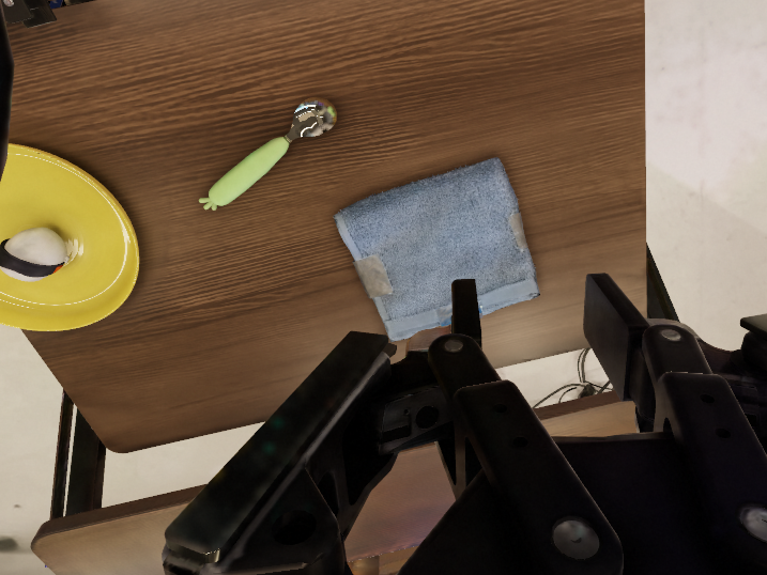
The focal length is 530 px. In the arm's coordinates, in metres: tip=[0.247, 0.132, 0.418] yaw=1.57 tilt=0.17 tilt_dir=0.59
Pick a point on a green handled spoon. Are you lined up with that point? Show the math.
Green handled spoon: pixel (247, 174)
Spot straight below the gripper: (431, 85)
Gap right in the picture ≈ -0.163 m
Gap up in the picture ≈ -0.063 m
Picture right, in the arm's axes = (cos(yaw), sin(yaw)) = (cos(1.57), sin(1.57)) = (0.001, 1.000)
Picture up, in the arm's axes = (-sin(yaw), cos(yaw)) = (-1.000, 0.001)
Move = gap right · picture right + gap up · picture up = -0.163 · (0.001, 1.000) + (-0.063) · (-1.000, 0.001) = (0.063, -0.163) m
Target = tip + move = (0.247, 0.132) + (0.063, -0.163) = (0.310, -0.031) m
Length of the move = √(0.063² + (-0.163)²) = 0.175 m
Lined up (within 0.02 m)? 0.175 ≥ 0.02, so no
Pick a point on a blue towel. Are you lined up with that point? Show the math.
Blue towel: pixel (432, 232)
Spot straight below the gripper: (431, 85)
Gap right in the picture ≈ -0.006 m
Gap up in the picture ≈ -0.139 m
Picture right, in the arm's axes = (cos(yaw), sin(yaw)) = (cos(1.57), sin(1.57)) = (0.001, 1.000)
Picture up, in the arm's axes = (-sin(yaw), cos(yaw)) = (-1.000, 0.001)
Move = gap right · picture right + gap up · picture up = -0.006 · (0.001, 1.000) + (-0.139) · (-1.000, 0.001) = (0.139, -0.006) m
Target = tip + move = (0.247, 0.132) + (0.139, -0.006) = (0.386, 0.126) m
Length of the move = √(0.139² + (-0.006)²) = 0.139 m
Lined up (within 0.02 m)? 0.139 ≥ 0.02, so no
